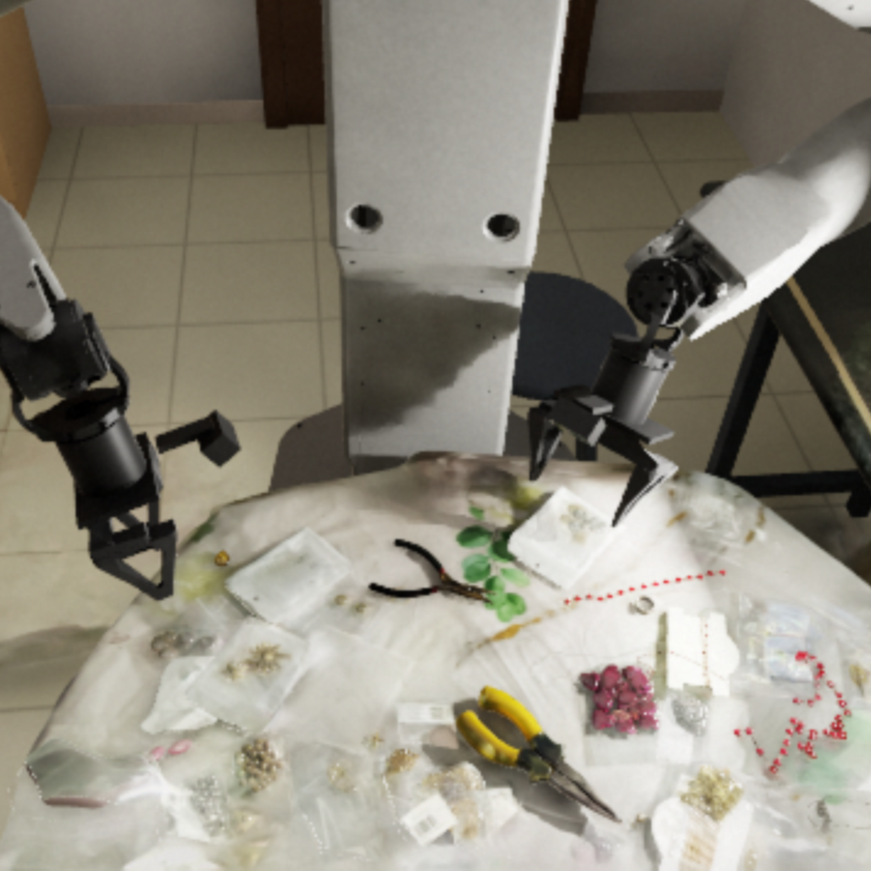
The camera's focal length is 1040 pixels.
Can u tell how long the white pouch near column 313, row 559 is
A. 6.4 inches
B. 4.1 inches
B
